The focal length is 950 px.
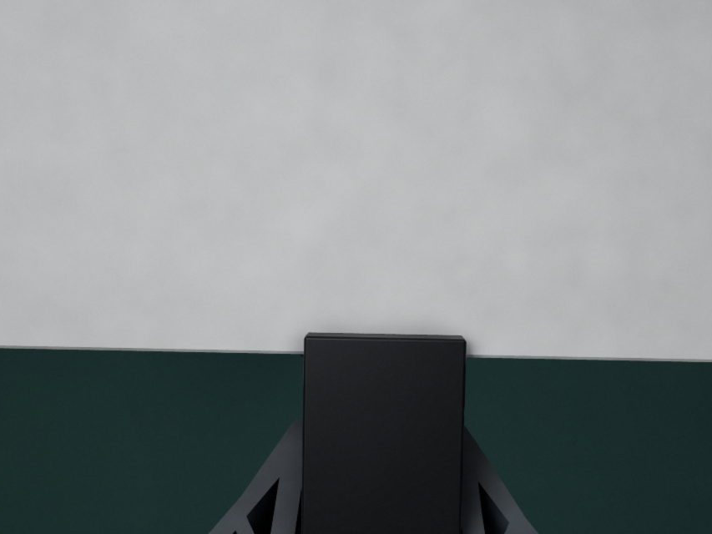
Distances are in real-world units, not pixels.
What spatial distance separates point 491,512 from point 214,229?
0.123 ft

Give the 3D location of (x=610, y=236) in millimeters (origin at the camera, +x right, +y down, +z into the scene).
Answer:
(22, -3, 82)

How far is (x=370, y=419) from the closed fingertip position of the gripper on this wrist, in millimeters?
27

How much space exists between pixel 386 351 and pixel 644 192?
0.086 feet

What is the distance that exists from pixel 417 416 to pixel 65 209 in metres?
0.04

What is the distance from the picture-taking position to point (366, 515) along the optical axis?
83 millimetres

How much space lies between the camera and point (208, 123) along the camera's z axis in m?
0.08

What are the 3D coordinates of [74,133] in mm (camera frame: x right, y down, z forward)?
(-24, -11, 83)

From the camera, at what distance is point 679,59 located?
8.1 centimetres

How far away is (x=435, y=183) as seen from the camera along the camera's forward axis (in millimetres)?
82

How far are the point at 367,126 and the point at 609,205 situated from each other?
22 millimetres

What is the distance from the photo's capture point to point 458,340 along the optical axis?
0.08m

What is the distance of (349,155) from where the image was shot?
82mm

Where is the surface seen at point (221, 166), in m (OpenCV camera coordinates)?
(-0.012, -0.009, 0.082)

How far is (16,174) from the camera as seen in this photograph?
83 mm

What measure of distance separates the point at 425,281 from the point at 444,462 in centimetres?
1.6

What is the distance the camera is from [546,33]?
8.1 cm

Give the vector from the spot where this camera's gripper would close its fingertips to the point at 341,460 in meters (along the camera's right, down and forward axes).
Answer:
(-0.004, -0.005, -0.025)

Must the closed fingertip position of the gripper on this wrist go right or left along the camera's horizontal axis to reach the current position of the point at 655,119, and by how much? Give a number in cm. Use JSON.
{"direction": "right", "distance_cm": 2.3}

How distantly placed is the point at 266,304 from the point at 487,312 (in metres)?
0.02

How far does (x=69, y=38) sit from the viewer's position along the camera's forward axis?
0.268ft
